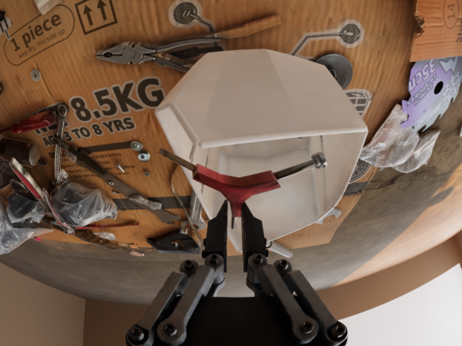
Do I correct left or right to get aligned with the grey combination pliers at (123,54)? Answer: left
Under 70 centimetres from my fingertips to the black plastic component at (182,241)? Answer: yes
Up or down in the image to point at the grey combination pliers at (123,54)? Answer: up
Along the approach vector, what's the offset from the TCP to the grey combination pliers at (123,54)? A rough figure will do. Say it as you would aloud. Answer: nine centimetres
